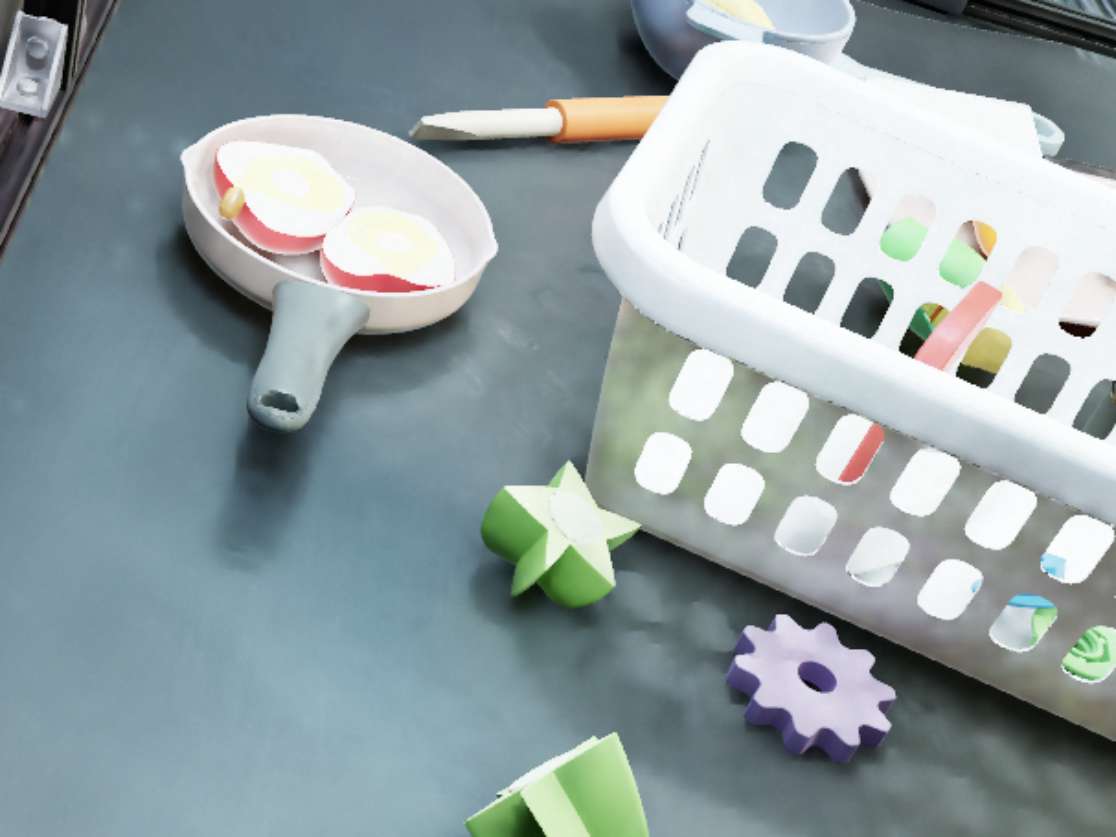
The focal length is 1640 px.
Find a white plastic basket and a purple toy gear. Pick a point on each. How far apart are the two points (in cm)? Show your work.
White plastic basket: pixel (677, 429), depth ≈ 52.0 cm
Purple toy gear: pixel (841, 722), depth ≈ 50.3 cm
Difference across the image ≈ 10.2 cm
Depth difference = 52.0 - 50.3 = 1.7 cm
Straight-line distance = √(difference across the image² + depth difference²) = √(10.2² + 1.7²) = 10.3 cm
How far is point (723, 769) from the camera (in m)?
0.49
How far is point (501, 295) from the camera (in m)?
0.65
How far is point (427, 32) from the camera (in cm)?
81.5
